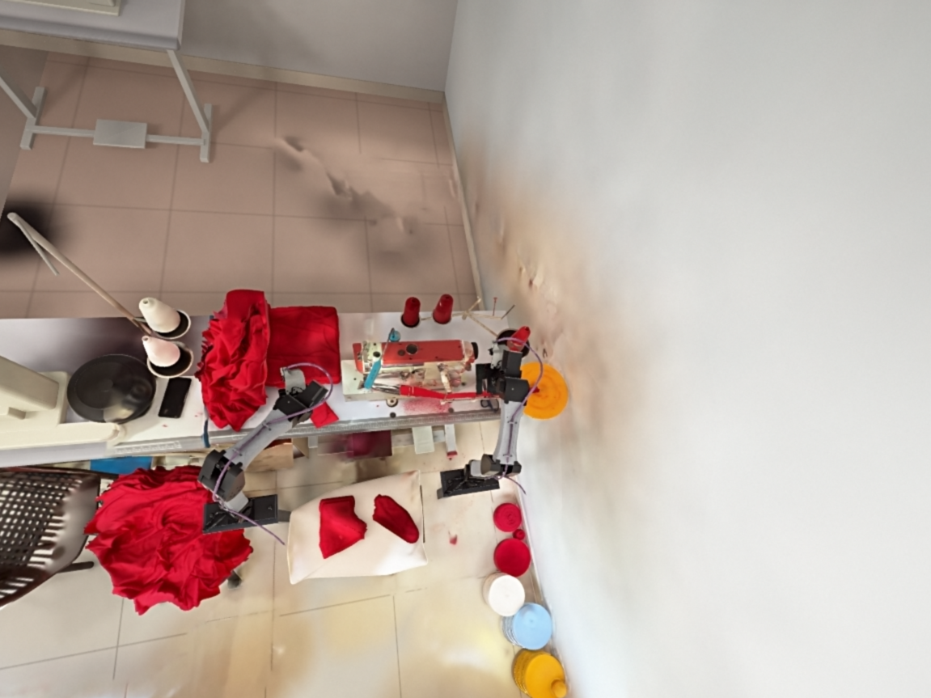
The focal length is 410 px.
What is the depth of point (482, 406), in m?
1.702
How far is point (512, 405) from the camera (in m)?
1.131
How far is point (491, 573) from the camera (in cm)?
217.5
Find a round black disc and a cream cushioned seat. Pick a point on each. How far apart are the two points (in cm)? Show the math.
Round black disc: pixel (108, 401), depth ≈ 135.3 cm
Cream cushioned seat: pixel (392, 552), depth ≈ 169.7 cm
Gap across the image ≈ 108.0 cm
Depth gap = 169.7 - 135.3 = 34.4 cm
Total distance = √(gap across the image² + depth gap²) = √(108.0² + 34.4²) = 113.3 cm
